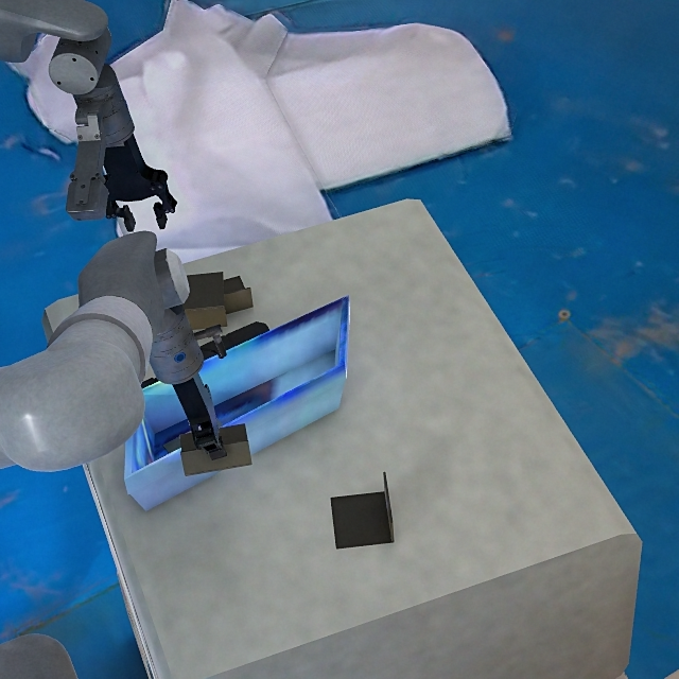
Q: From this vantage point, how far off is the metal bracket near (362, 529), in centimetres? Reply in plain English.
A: The camera is separated from the metal bracket near (362, 529) by 191 cm.
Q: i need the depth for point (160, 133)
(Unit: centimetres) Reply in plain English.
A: The distance from the camera to point (160, 133) is 366 cm.
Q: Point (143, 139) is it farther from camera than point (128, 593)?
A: yes
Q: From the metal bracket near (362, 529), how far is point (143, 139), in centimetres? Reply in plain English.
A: Point (143, 139) lies at a distance from the metal bracket near (362, 529) of about 196 cm.
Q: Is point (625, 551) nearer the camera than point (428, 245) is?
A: yes
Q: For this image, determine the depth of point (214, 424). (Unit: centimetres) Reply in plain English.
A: From the viewpoint of this photo, point (214, 424) is 179 cm away.
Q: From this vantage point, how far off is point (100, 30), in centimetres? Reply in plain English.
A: Point (100, 30) lies at roughly 182 cm from the camera.
